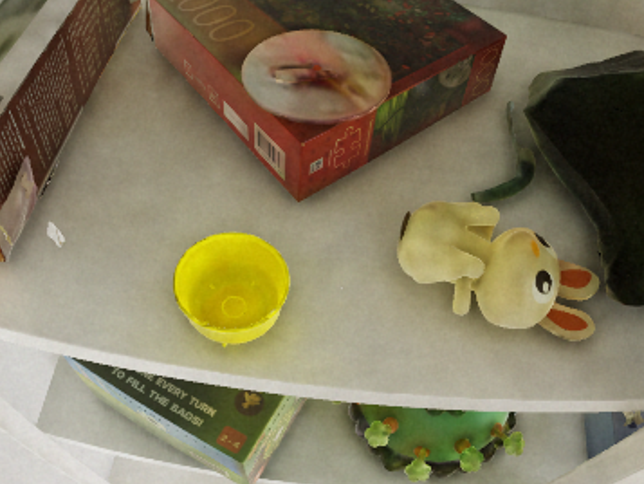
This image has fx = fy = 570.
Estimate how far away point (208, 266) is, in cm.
31.2
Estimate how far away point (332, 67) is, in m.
0.367
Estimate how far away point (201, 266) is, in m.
0.307
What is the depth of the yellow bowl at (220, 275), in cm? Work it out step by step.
Real size ≈ 6.0 cm
Edges: (193, 245), (272, 324)
Apparent size = √((272 - 193)² + (324 - 245)²) = 112 px
Distance from the camera = focal length · real size / apparent size = 570 · 6.0 / 112 = 30.5 cm
